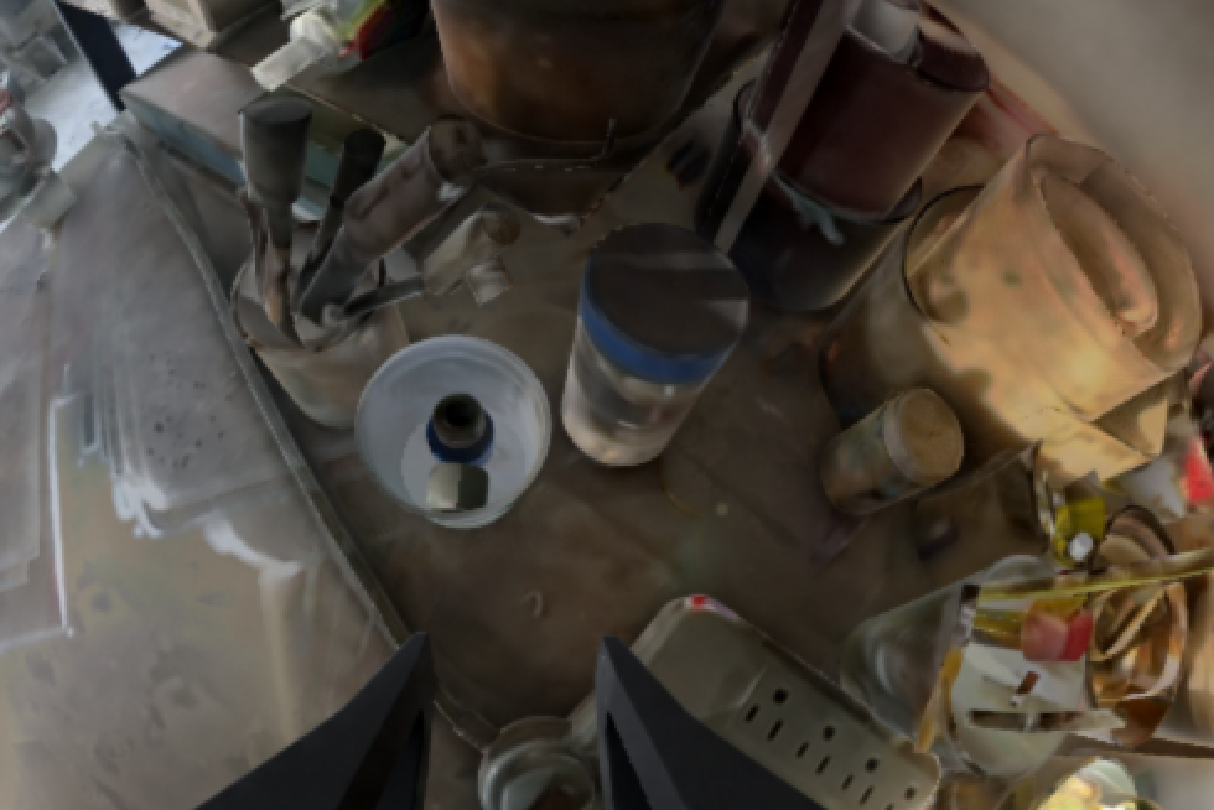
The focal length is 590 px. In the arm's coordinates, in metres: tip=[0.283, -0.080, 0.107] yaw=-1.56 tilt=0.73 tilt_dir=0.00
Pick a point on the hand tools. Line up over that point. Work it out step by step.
Hand tools: at (367, 231)
Going straight down, the gripper lands at: (513, 642)
Gap right in the image: about -0.040 m
Gap up in the image: about 0.103 m
Image right, in the arm's axes = (cos(yaw), sin(yaw)) = (cos(-1.56), sin(-1.56)) = (0.011, -1.000)
Image up, in the arm's axes = (-sin(yaw), cos(yaw)) = (1.000, 0.011)
Move = gap right * image right + gap up * image up = -0.040 * (0.011, -1.000) + 0.103 * (1.000, 0.011) = (0.103, 0.041) m
Goal = tip + move = (0.283, -0.080) + (0.103, 0.041) = (0.386, -0.039) m
Distance to move = sqrt(0.103^2 + 0.041^2) = 0.111 m
Already lined up (within 0.02 m)? 0.111 >= 0.02, so no
